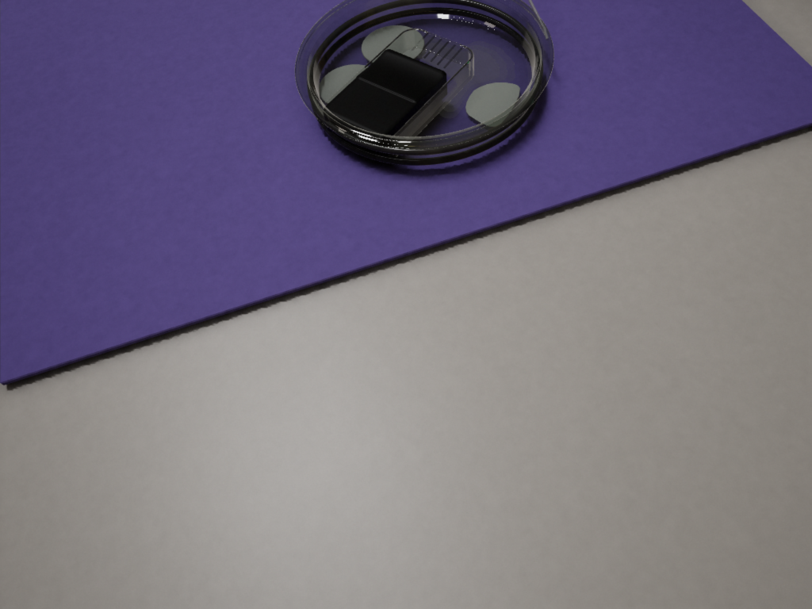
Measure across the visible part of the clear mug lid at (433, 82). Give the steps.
Physical size ≈ 7.8 cm
Edges: (295, 82), (547, 82)
Size in pixels = 547 - 295 = 252 px
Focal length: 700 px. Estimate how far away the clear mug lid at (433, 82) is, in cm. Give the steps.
Depth = focal length * physical size / size in pixels = 700 * 7.8 / 252 = 21.7 cm
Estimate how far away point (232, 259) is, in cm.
20.1
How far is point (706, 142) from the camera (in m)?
0.210
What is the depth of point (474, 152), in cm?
21.0
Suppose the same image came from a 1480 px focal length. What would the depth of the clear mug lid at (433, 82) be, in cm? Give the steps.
Depth = focal length * physical size / size in pixels = 1480 * 7.8 / 252 = 45.8 cm
